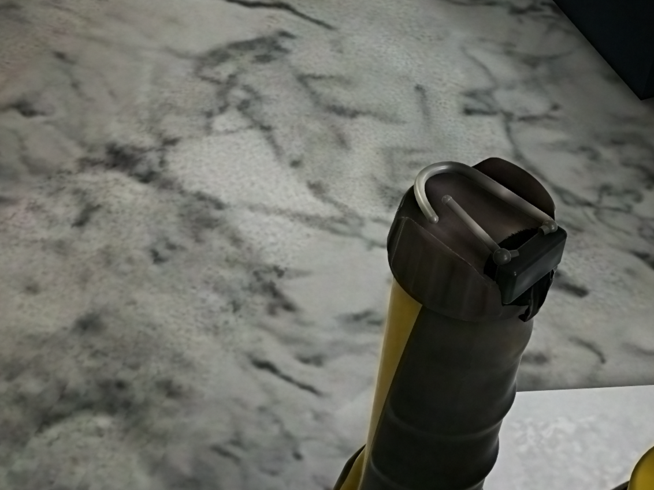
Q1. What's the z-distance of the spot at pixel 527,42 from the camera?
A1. Roughly 1.048 metres.

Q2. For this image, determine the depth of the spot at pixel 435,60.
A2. Roughly 1.030 metres.

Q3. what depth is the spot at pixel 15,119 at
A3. Roughly 0.967 metres.

